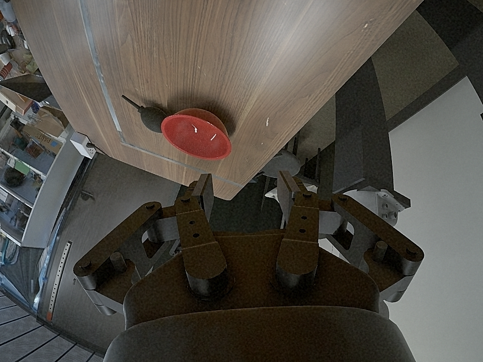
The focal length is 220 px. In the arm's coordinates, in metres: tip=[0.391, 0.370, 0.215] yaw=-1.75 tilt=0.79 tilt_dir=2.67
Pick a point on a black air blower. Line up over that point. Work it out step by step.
Black air blower: pixel (150, 113)
Going straight down, the gripper lands at: (287, 30)
Offset right in the picture ≈ -0.269 m
Offset up in the picture ≈ -0.201 m
Picture right, in the arm's axes = (cos(yaw), sin(yaw)) = (cos(-1.75), sin(-1.75)) = (-0.178, -0.984)
Picture up, in the arm's axes = (-sin(yaw), cos(yaw)) = (0.984, -0.178)
Move = offset right × picture right + offset up × picture up = -0.269 × (-0.178, -0.984) + (-0.201) × (0.984, -0.178) = (-0.150, 0.300) m
Target = tip + move = (0.391, 0.370) + (-0.150, 0.300) = (0.241, 0.670) m
Length of the move = √((-0.150)² + 0.300²) = 0.335 m
Lined up already (within 0.02 m)? 0.335 ≥ 0.02, so no
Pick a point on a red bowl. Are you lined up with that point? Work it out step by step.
Red bowl: pixel (195, 124)
Going straight down, the gripper lands at: (287, 30)
Offset right in the picture ≈ -0.180 m
Offset up in the picture ≈ -0.258 m
Picture right, in the arm's axes = (cos(yaw), sin(yaw)) = (cos(-1.75), sin(-1.75)) = (-0.178, -0.984)
Picture up, in the arm's axes = (-sin(yaw), cos(yaw)) = (0.984, -0.178)
Move = offset right × picture right + offset up × picture up = -0.180 × (-0.178, -0.984) + (-0.258) × (0.984, -0.178) = (-0.222, 0.223) m
Target = tip + move = (0.391, 0.370) + (-0.222, 0.223) = (0.169, 0.593) m
Length of the move = √((-0.222)² + 0.223²) = 0.315 m
Lined up (within 0.02 m)? 0.315 ≥ 0.02, so no
